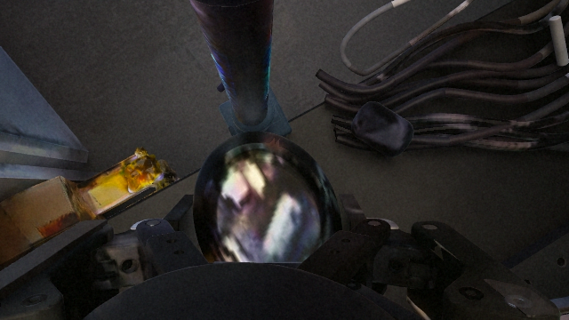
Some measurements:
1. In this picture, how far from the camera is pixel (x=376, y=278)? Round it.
14 centimetres
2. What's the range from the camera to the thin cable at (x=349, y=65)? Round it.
24 centimetres
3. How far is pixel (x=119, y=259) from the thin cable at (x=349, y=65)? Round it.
17 centimetres
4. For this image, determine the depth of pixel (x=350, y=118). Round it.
24 centimetres
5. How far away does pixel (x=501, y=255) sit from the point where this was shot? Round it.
24 centimetres
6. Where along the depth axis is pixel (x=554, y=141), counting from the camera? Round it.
24 centimetres
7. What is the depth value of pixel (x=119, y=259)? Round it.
14 centimetres
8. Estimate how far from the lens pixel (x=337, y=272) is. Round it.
10 centimetres
